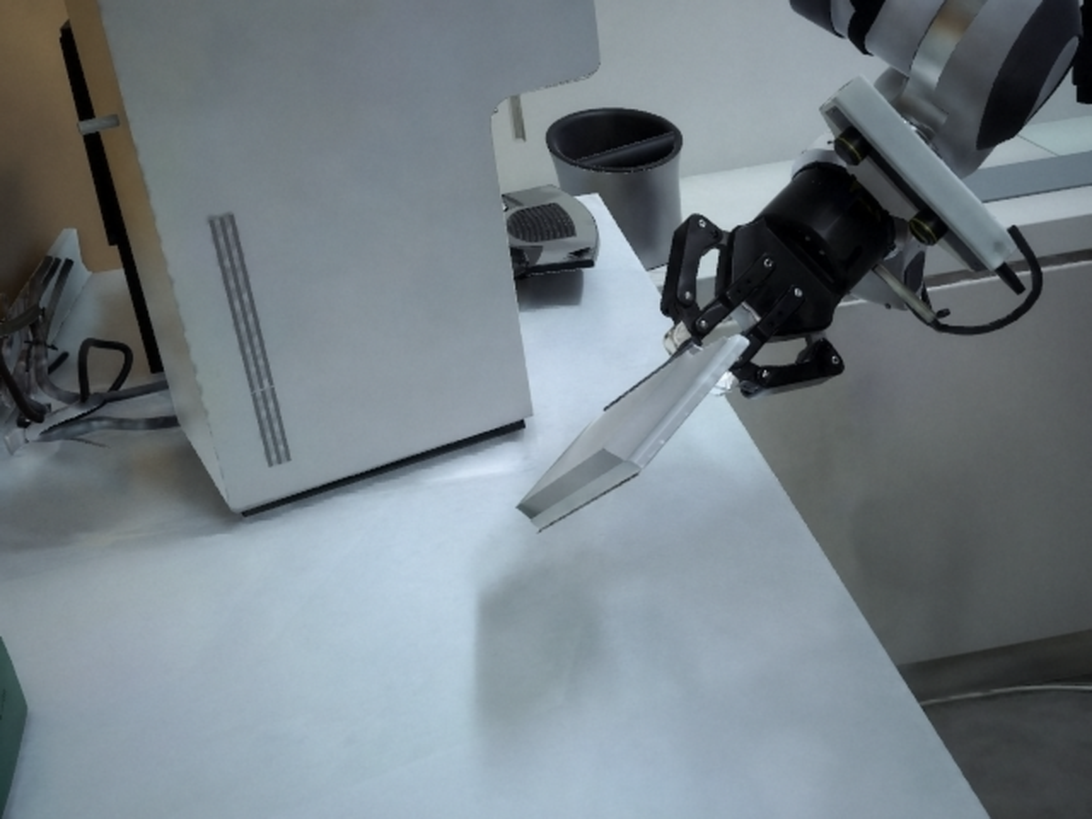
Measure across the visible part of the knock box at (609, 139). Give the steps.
Real size ≈ 17.0 cm
Opposite edges: (546, 139), (682, 139)
Size in pixels = 682 - 546 = 136 px
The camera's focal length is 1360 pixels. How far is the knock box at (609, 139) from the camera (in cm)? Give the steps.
Distance = focal length × real size / size in pixels = 1360 × 17.0 / 136 = 170.0 cm
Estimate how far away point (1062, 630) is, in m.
1.951
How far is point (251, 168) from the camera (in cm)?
87.2
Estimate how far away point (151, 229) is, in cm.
88.6
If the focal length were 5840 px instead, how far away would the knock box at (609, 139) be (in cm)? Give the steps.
Distance = focal length × real size / size in pixels = 5840 × 17.0 / 136 = 730.0 cm
